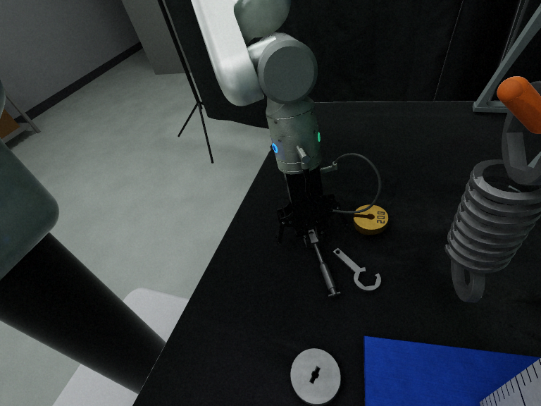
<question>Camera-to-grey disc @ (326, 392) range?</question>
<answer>It's roughly 31.6 centimeters from the lens.</answer>
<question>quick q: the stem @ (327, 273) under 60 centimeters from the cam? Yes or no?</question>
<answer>yes</answer>
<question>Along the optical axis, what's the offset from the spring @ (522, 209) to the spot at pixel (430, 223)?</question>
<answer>by 37.1 centimeters</answer>
